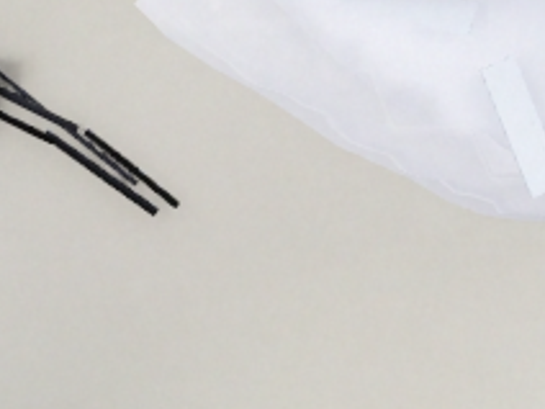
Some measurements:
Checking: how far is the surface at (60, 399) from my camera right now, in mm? 362
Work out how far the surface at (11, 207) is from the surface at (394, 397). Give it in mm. 95
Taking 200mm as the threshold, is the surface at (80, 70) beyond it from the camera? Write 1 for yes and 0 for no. 1
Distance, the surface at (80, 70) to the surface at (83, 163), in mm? 22
